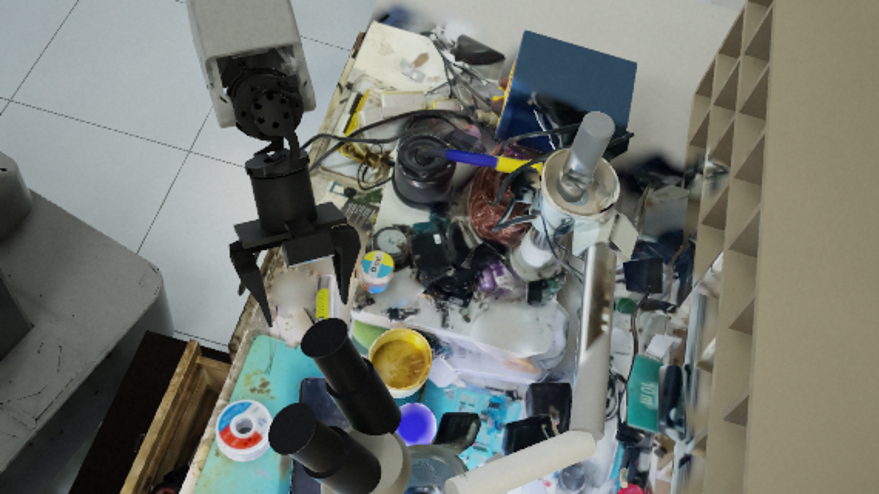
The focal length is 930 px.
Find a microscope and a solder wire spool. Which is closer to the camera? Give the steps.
Microscope: at (367, 436), depth ≈ 69.8 cm
Solder wire spool: at (241, 429), depth ≈ 97.9 cm
Comparison: 69.8 < 97.9
Answer: microscope
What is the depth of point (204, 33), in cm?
86.3
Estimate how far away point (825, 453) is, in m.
0.760
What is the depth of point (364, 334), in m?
1.053
